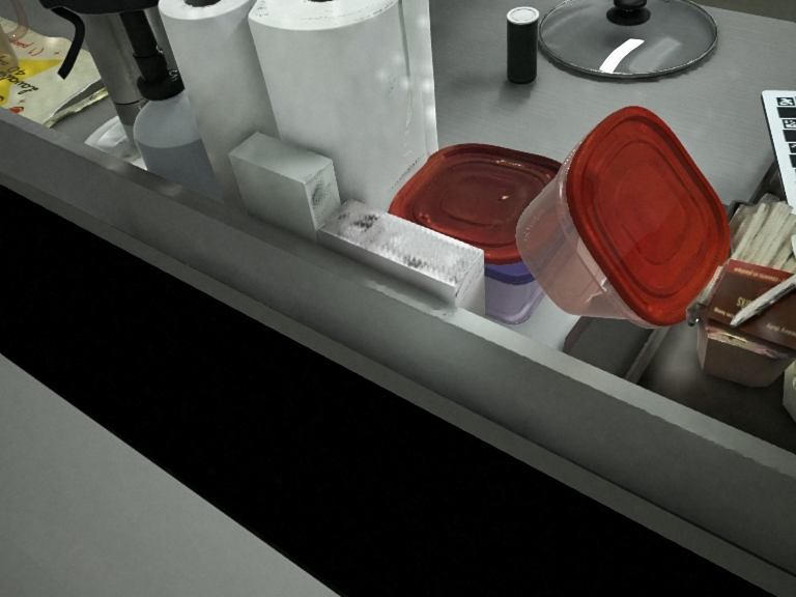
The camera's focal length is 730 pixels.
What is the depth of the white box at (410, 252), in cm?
64.3
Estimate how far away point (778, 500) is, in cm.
47.3
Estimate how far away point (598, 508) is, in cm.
64.5
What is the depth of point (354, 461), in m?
0.933
